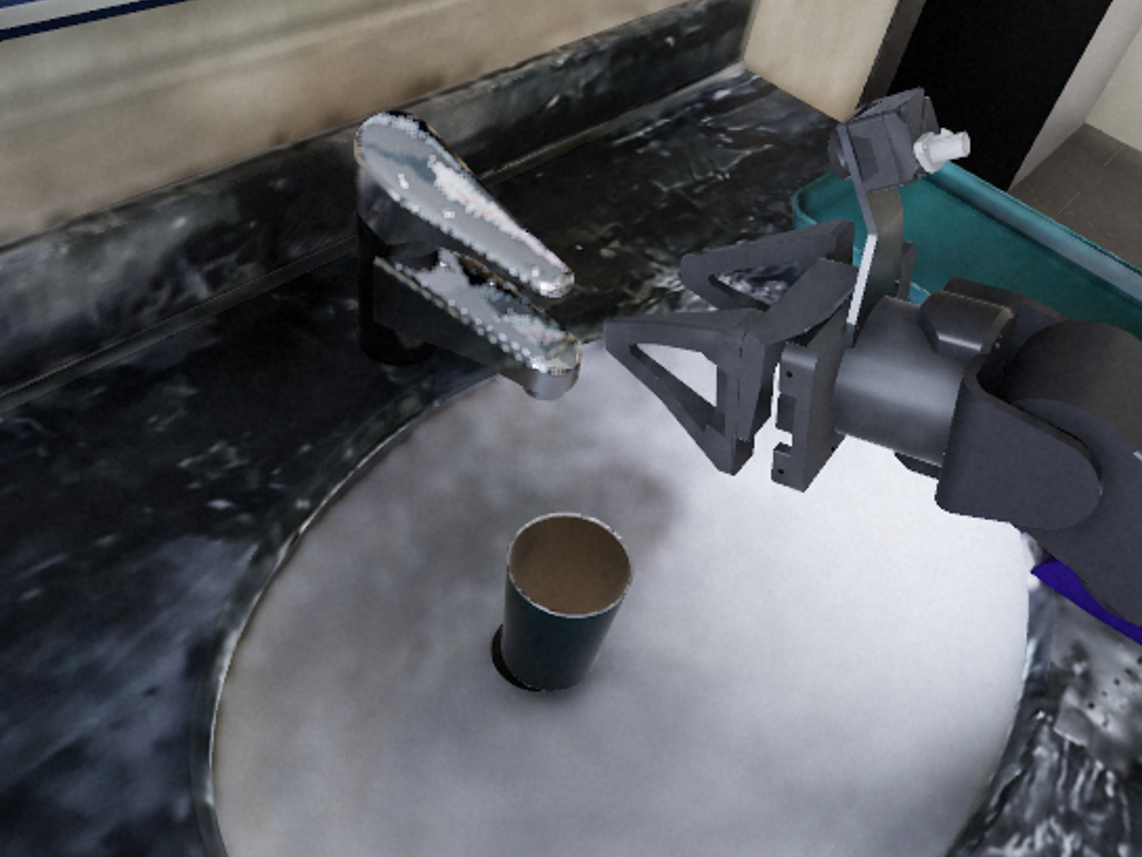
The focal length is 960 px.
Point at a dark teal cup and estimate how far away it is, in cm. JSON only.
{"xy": [562, 631], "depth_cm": 55.3}
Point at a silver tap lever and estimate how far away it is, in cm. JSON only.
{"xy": [405, 154], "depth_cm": 44.4}
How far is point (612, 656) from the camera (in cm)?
64.7
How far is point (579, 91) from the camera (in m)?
0.681
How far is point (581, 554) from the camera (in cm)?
61.0
